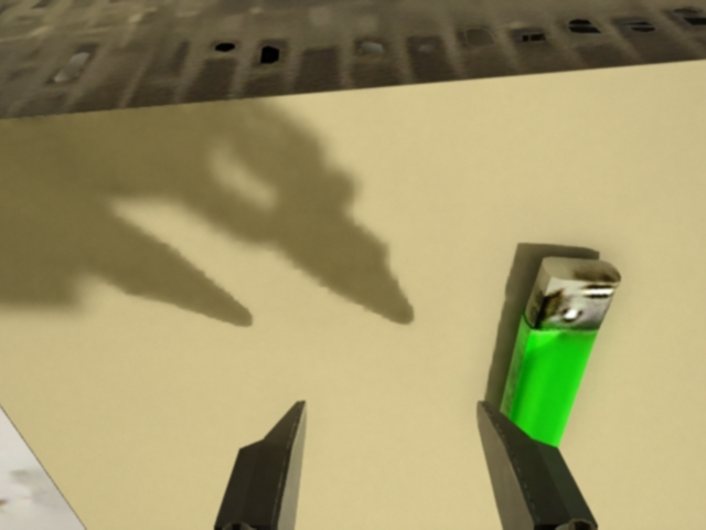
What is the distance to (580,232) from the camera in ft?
0.578

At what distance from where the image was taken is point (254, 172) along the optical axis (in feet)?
0.537

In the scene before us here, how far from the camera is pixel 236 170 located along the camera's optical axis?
0.163 m

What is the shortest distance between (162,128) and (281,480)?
9.1 cm

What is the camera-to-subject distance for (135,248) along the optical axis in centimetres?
17.9

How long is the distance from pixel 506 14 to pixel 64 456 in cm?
22.4

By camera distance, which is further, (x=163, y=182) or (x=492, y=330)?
(x=492, y=330)

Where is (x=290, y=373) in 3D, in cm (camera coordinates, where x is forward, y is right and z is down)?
(21.2, -2.2, 3.8)

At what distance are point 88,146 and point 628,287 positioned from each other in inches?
6.35

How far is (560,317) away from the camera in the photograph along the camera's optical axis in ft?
0.587

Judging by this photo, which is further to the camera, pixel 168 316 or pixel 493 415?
pixel 168 316

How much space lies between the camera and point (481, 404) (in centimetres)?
17.0

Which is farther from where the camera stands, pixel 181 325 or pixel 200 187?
pixel 181 325

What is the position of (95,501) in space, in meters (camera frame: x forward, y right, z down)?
(0.260, -0.109, 0.100)

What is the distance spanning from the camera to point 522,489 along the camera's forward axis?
127 millimetres

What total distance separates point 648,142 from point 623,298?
0.055 metres

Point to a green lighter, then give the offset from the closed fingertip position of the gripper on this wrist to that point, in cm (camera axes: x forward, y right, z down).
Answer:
(530, 401), offset (2.5, 4.8, 0.4)

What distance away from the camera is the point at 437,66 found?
154mm
